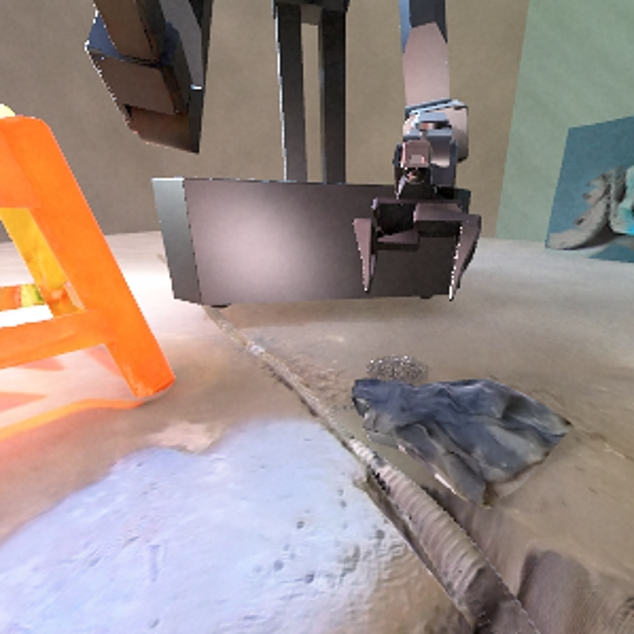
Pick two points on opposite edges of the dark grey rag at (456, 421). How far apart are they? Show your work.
True size ≈ 16.5 cm
Edge pixels: (388, 379), (533, 470)
Size in the image = √((533 − 388)² + (470 − 379)²) = 171 px
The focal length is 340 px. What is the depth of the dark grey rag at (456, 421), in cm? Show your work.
Depth = focal length × true size / size in the image = 340 × 16.5 / 171 = 32.8 cm
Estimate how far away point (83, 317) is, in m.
0.332
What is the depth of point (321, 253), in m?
0.626
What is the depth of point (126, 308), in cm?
35.7
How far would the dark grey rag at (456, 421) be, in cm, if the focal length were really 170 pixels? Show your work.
Depth = focal length × true size / size in the image = 170 × 16.5 / 171 = 16.4 cm
